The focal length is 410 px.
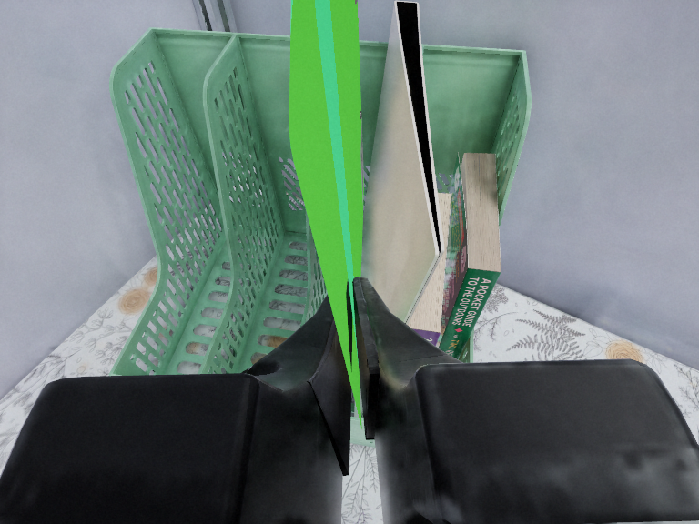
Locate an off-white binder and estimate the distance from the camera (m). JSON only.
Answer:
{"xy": [394, 204], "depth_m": 0.263}

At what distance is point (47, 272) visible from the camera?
0.44 m

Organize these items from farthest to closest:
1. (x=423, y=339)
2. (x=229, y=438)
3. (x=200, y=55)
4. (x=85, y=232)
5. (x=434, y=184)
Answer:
(x=85, y=232) > (x=200, y=55) > (x=434, y=184) > (x=423, y=339) > (x=229, y=438)

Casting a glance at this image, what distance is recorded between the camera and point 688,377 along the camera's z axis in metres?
0.45

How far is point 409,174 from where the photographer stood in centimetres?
22.3

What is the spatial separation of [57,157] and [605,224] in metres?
0.56

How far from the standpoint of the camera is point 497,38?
1.143 feet

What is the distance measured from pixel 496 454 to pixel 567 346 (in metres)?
0.51

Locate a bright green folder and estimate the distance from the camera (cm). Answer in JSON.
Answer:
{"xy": [312, 119], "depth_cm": 5.0}

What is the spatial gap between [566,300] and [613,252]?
0.11 m

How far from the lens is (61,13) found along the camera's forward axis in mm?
354

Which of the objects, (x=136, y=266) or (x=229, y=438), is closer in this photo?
(x=229, y=438)

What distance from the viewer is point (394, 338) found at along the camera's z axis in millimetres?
91

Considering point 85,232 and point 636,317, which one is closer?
point 85,232

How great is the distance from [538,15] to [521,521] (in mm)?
387

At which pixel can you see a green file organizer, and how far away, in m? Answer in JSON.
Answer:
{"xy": [212, 74], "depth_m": 0.319}

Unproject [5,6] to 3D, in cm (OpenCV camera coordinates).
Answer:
(-27.1, -20.1, 31.9)

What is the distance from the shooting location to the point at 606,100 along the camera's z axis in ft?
1.11

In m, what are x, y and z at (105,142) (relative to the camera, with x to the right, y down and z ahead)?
(-0.263, -0.129, 0.436)

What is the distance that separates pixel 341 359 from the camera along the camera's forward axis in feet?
0.35
